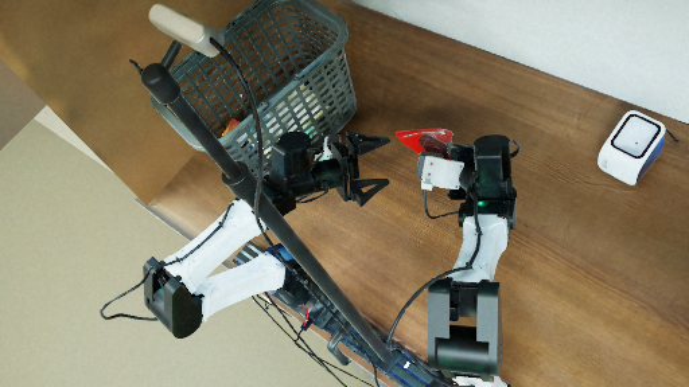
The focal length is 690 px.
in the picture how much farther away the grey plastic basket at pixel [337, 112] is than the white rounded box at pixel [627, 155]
Something like 0.34 m.
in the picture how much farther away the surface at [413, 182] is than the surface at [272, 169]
Something like 0.33 m.
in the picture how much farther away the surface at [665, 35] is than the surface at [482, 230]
Something like 0.29 m.
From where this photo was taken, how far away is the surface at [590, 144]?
Roughly 1.50 m.
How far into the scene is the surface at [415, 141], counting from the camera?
Roughly 1.32 m from the viewpoint.
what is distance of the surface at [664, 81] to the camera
Its depth is about 1.40 m.
